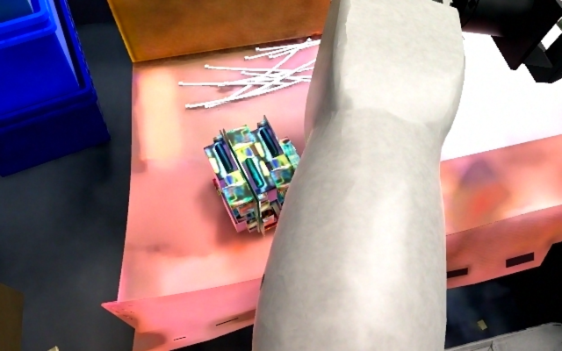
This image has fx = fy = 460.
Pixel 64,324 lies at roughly 1206 mm from the camera.
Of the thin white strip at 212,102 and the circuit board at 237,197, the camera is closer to the circuit board.
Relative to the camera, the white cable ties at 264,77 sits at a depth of 622 mm.
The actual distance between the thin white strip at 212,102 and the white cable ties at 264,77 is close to 80 mm.
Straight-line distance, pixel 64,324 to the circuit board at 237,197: 997 mm.
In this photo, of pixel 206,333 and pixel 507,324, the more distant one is pixel 507,324.
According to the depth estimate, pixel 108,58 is 1608 mm from the camera.
